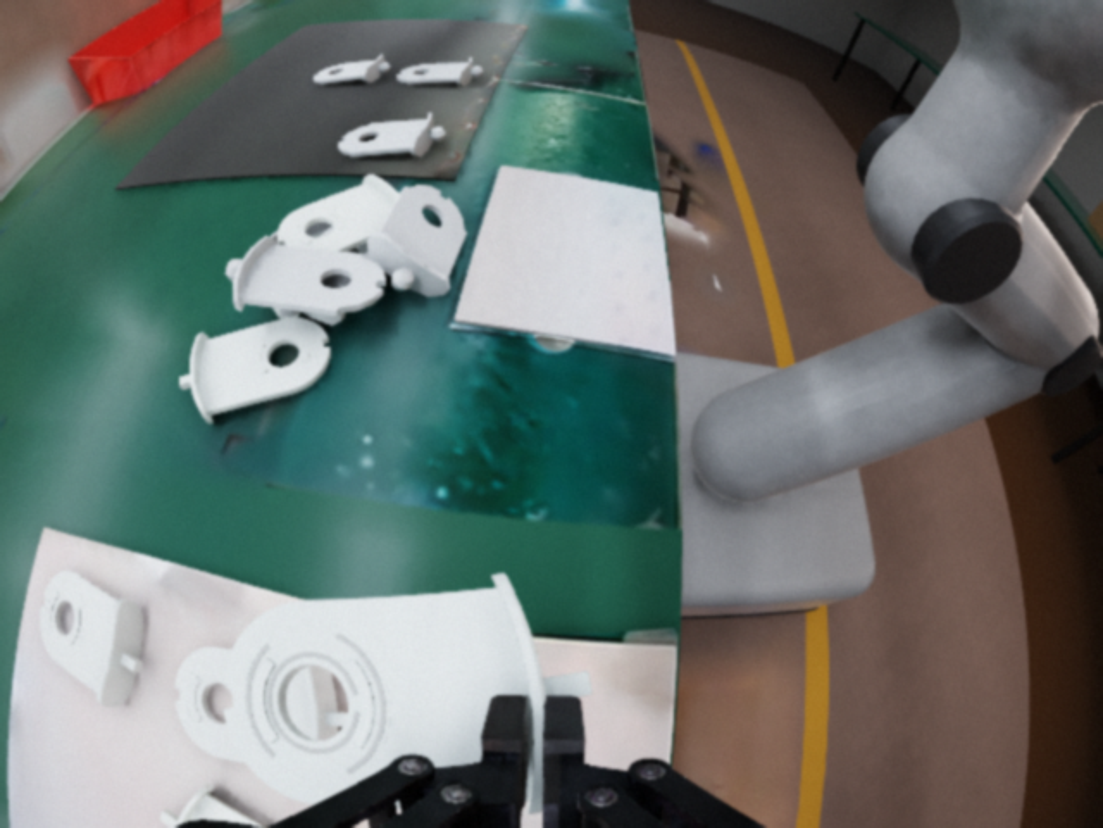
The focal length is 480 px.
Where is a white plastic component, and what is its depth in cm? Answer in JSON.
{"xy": [269, 280], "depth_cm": 23.1}
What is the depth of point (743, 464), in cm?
62.8
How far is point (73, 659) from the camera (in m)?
0.139
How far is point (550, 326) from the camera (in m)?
0.286
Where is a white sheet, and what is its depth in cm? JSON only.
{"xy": [540, 233], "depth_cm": 32.6}
